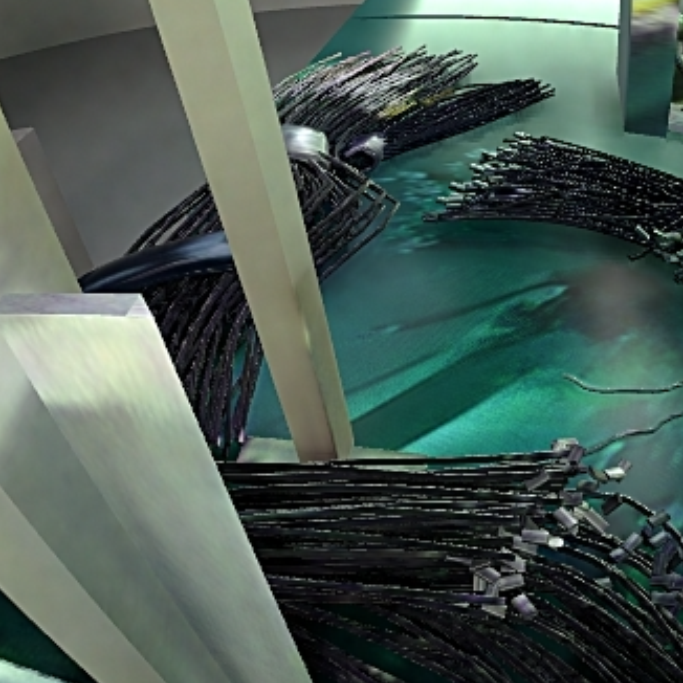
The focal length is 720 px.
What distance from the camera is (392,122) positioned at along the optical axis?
0.81m

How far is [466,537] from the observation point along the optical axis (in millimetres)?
391

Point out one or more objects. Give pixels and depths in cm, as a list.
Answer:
- loose black cables (394, 499): 41.1 cm

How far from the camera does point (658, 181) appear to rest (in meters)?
0.66

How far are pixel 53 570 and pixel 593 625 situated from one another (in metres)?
0.31

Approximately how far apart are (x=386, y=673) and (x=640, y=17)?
0.72m

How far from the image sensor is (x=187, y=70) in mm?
293

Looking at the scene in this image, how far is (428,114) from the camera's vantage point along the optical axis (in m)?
0.81

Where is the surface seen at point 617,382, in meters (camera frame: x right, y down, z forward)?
(0.206, 0.024, 0.516)

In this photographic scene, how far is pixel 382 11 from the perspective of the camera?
4.176 ft

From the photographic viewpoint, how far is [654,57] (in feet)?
2.42

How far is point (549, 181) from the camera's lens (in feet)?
2.19

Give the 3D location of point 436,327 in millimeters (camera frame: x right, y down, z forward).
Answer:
(77, -12, 583)

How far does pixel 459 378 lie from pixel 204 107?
305mm

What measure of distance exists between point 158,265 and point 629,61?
1.878 ft
